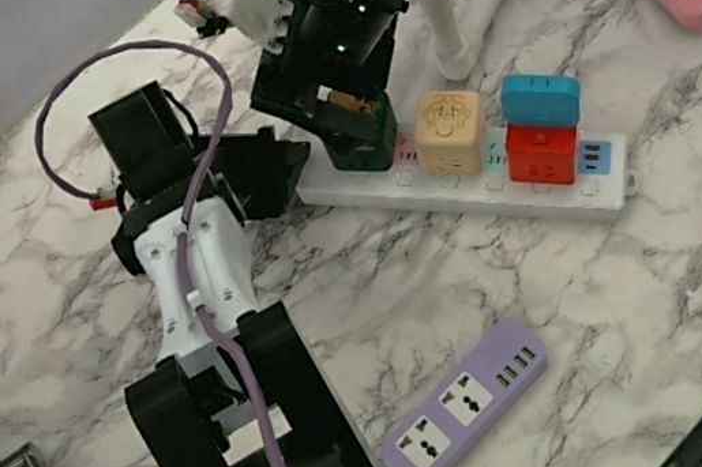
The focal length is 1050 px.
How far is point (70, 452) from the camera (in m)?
0.920
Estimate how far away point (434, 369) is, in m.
0.909
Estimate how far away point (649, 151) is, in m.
0.979
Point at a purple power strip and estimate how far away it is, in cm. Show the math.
Position in the image: (415, 454)
Edge pixels: (436, 388), (485, 434)
Size in pixels = √((485 − 436)² + (434 − 388)²) = 67 px
Physical size ≈ 5.5 cm
Distance = focal length × physical size ÷ size in pixels = 1050 × 5.5 ÷ 67 = 86.2 cm
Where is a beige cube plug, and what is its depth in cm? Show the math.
Position in the image: (436, 128)
Edge pixels: (449, 91), (449, 175)
Size in pixels = 175 − 91 = 84 px
Physical size ≈ 7.7 cm
Distance = focal length × physical size ÷ size in pixels = 1050 × 7.7 ÷ 84 = 96.2 cm
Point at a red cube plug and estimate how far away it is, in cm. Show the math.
Position in the image: (526, 145)
Edge pixels: (506, 153), (577, 153)
Size in pixels = 577 − 506 = 71 px
Physical size ≈ 6.1 cm
Distance = focal length × physical size ÷ size in pixels = 1050 × 6.1 ÷ 71 = 90.2 cm
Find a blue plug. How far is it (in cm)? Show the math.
Position in the image: (548, 90)
Edge pixels: (500, 99), (580, 102)
Size in pixels = √((580 − 500)² + (102 − 99)²) = 80 px
Physical size ≈ 6.6 cm
Distance = focal length × physical size ÷ size in pixels = 1050 × 6.6 ÷ 80 = 86.6 cm
